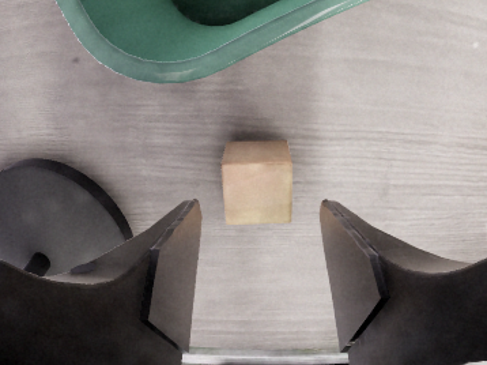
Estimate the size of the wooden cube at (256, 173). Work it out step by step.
True span: about 4.0 cm
Endpoints: (256, 140), (256, 223)
Apparent span = 223 - 140 = 83 px
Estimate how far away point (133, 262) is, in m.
0.080
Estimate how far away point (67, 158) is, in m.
0.175
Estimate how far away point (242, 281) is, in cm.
21.7
